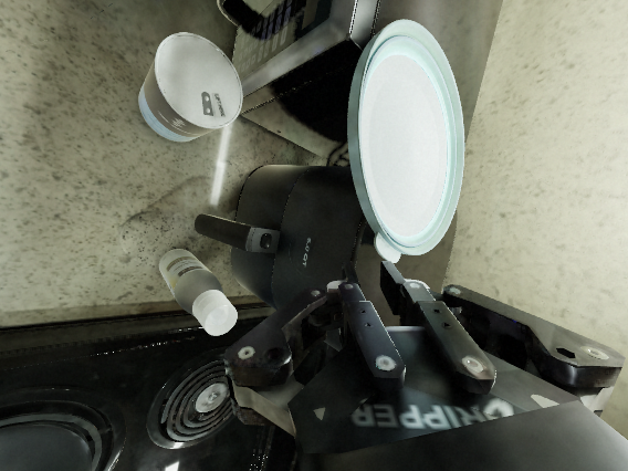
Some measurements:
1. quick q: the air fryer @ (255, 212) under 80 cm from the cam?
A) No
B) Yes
B
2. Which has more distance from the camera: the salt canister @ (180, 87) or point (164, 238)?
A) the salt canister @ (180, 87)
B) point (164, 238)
B
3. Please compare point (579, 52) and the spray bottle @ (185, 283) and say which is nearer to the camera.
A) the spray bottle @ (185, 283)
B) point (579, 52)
A
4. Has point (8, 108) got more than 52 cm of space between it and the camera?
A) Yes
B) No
B
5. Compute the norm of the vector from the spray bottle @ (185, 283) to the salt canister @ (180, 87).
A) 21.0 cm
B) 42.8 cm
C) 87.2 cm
A
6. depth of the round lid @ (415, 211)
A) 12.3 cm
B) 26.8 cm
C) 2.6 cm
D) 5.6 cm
B
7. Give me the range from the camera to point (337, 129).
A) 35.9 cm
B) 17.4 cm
A
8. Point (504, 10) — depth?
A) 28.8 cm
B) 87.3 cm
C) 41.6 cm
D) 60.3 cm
C
